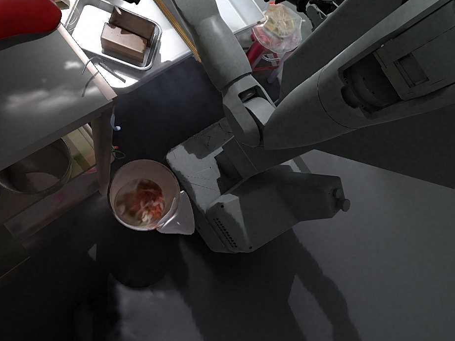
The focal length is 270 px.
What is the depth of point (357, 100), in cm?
37.0
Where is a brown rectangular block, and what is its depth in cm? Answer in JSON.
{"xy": [135, 48], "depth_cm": 76.3}
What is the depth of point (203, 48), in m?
0.66
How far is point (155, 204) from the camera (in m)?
1.14
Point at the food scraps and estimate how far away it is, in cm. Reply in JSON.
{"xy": [134, 201], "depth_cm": 111.1}
